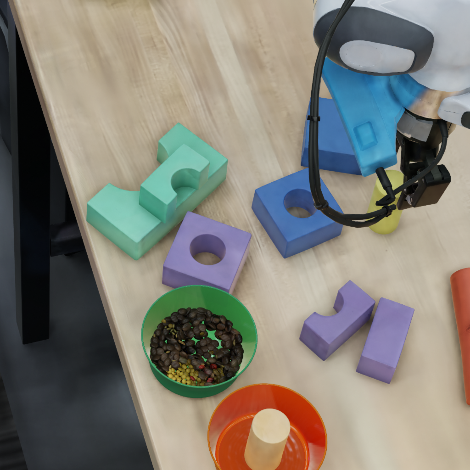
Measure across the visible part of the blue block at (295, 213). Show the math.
Actual size ≈ 8.5 cm
Endpoints: (275, 180), (315, 246)
Apparent size = √((315 − 275)² + (246 − 180)²) = 77 px
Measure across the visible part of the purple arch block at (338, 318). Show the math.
Actual size ≈ 8.6 cm
Endpoints: (307, 347), (366, 293)
Apparent size = √((366 − 307)² + (347 − 293)²) = 80 px
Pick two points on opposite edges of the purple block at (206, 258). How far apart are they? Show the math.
Actual size ≈ 8.1 cm
Endpoints: (171, 246), (241, 271)
Apparent size = √((241 − 171)² + (271 − 246)²) = 74 px
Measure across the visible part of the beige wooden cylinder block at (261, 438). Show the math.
Actual size ≈ 3.7 cm
Endpoints: (248, 435), (284, 445)
Apparent size = √((284 − 248)² + (445 − 435)²) = 37 px
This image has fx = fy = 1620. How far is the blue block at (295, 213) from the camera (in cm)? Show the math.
Depth = focal length × actual size ÷ apparent size = 1620 × 8.5 ÷ 77 = 178.8 cm
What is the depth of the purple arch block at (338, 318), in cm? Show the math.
Depth = focal length × actual size ÷ apparent size = 1620 × 8.6 ÷ 80 = 174.2 cm
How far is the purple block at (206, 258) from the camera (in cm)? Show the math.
Depth = focal length × actual size ÷ apparent size = 1620 × 8.1 ÷ 74 = 177.3 cm
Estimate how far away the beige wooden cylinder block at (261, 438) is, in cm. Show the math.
Depth = focal length × actual size ÷ apparent size = 1620 × 3.7 ÷ 37 = 162.0 cm
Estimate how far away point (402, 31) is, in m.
1.48
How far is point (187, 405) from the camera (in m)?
1.69
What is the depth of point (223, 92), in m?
1.91
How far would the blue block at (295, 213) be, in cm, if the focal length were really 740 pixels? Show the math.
Depth = focal length × actual size ÷ apparent size = 740 × 8.5 ÷ 77 = 81.7 cm
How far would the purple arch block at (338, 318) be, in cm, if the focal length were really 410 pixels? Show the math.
Depth = focal length × actual size ÷ apparent size = 410 × 8.6 ÷ 80 = 44.1 cm
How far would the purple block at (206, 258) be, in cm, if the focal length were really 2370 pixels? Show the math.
Depth = focal length × actual size ÷ apparent size = 2370 × 8.1 ÷ 74 = 259.4 cm
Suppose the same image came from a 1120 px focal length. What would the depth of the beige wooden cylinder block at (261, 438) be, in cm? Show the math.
Depth = focal length × actual size ÷ apparent size = 1120 × 3.7 ÷ 37 = 112.0 cm
